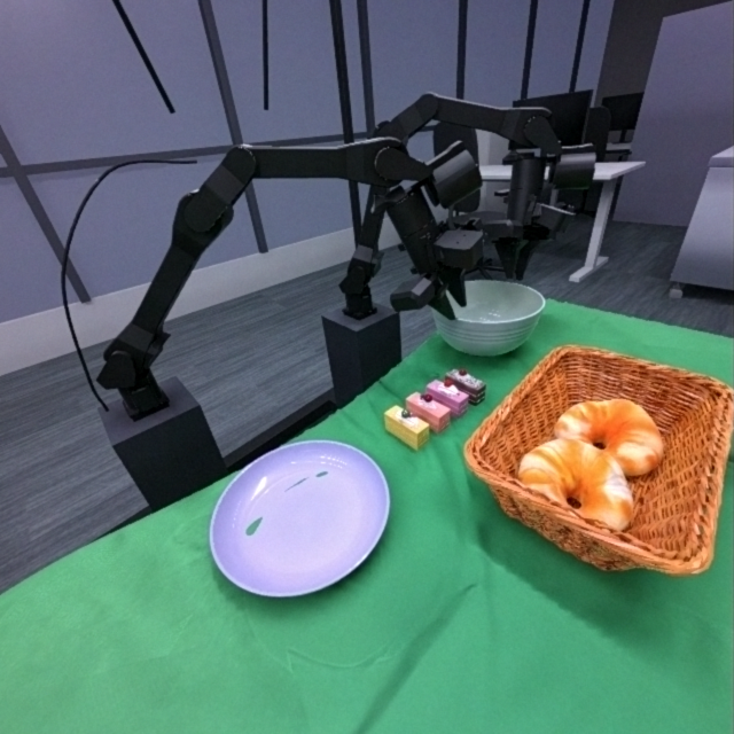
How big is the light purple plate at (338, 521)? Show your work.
Actual size: about 19.8 cm
Edges: (215, 560), (384, 476)
Size in pixels = sqrt((384 - 215)^2 + (560 - 476)^2) = 189 px
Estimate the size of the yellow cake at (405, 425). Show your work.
Actual size: about 7.1 cm
Edges: (386, 411), (428, 441)
Size in pixels = sqrt((428 - 386)^2 + (441 - 411)^2) = 52 px
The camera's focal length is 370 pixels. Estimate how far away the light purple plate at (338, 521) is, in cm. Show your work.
Distance = focal length * actual size / size in pixels = 370 * 19.8 / 189 = 38.8 cm
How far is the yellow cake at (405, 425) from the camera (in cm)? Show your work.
Distance = focal length * actual size / size in pixels = 370 * 7.1 / 52 = 50.5 cm
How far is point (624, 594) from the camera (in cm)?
33.0
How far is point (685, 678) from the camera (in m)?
0.278
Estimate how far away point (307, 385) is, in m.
1.910
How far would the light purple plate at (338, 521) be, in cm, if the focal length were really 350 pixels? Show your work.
Distance = focal length * actual size / size in pixels = 350 * 19.8 / 189 = 36.7 cm
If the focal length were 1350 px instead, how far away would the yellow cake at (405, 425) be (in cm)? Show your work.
Distance = focal length * actual size / size in pixels = 1350 * 7.1 / 52 = 184.3 cm
